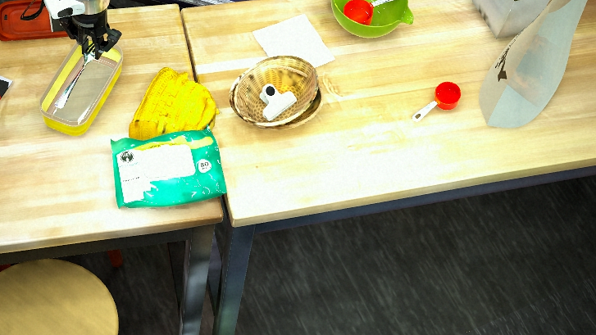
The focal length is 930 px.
What's the range from the camera to the translucent plastic bag near (534,74)? Answer in meters. Use a full sentence.
=> Seen from the camera, the translucent plastic bag near (534,74) lies at a depth of 2.03 m.
Looking at this photo, what's the depth of the brown wicker basket near (249,79)? Answer in meters. Use a full sentence.
=> From the lens, the brown wicker basket near (249,79) is about 2.12 m away.
Estimate the camera's range to the white paper napkin near (295,29). Answer in meters. Use a full sentence.
=> In camera coordinates, the white paper napkin near (295,29) has a depth of 2.28 m.
Could you tell me how far apart the translucent plastic bag near (534,74) and the brown wicker basket near (249,79) really are? Answer in meters. Use a full sentence.
=> A straight line from the translucent plastic bag near (534,74) to the brown wicker basket near (249,79) would be 0.63 m long.
How far does the camera sit from the yellow cloth near (164,101)? Answer in meters. Use a full sentence.
=> Along the camera's viewing axis, the yellow cloth near (164,101) is 2.06 m out.
